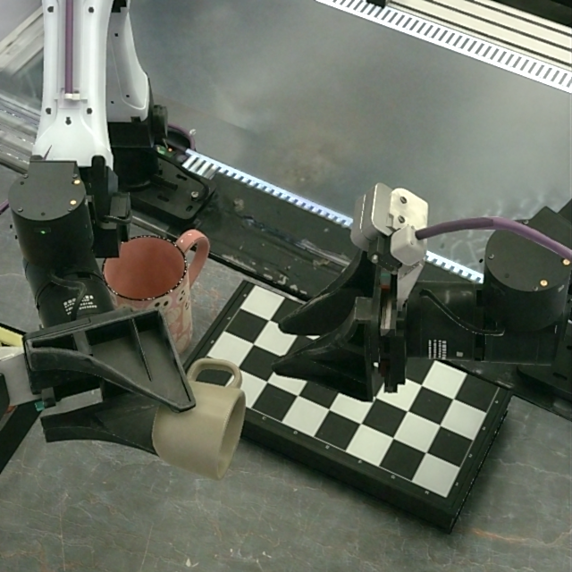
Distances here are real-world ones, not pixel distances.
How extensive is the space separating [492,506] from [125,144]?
21.90 inches

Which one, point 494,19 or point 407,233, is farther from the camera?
point 494,19

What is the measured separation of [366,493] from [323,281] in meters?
0.273

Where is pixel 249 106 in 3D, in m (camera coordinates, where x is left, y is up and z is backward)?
(0.047, 0.233, -1.470)

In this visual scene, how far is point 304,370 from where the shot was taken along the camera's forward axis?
85.7 cm

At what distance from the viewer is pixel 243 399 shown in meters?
0.828

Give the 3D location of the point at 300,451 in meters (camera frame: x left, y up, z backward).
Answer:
(-0.015, -0.165, -1.127)

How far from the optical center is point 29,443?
1155mm

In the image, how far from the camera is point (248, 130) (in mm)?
1442

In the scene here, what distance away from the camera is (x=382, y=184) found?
2.509ft

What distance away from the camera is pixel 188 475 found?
1.135m

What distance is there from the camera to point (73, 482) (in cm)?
112.9

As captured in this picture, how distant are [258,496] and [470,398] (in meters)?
0.237

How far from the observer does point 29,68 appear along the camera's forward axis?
4.960ft

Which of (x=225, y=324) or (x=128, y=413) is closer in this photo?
(x=128, y=413)

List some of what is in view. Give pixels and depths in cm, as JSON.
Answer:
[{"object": "beige cup", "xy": [198, 441], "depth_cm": 78.3}]

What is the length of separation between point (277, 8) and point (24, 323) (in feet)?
2.038

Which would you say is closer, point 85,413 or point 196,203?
point 85,413
